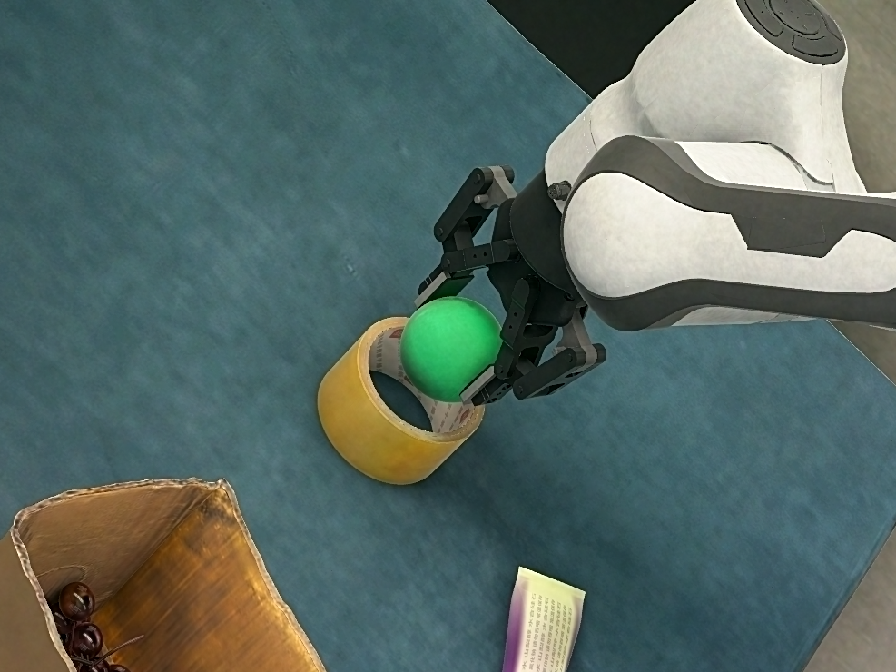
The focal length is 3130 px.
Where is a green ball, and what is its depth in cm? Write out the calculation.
Location: (438, 334)
Endpoints: (413, 386), (481, 305)
Size in pixels = sqrt((481 - 413)^2 + (386 - 305)^2) = 106 px
True size: about 6.3 cm
Distance = focal length * true size / size in pixels = 3130 * 6.3 / 106 = 186.0 cm
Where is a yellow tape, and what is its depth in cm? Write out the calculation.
Location: (380, 430)
Endpoints: (344, 354), (444, 460)
Size in pixels = sqrt((444 - 344)^2 + (460 - 354)^2) = 146 px
True size: about 9.0 cm
Distance = focal length * true size / size in pixels = 3130 * 9.0 / 146 = 192.9 cm
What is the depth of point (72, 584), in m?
1.682
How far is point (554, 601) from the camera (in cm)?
193.8
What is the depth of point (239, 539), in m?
1.644
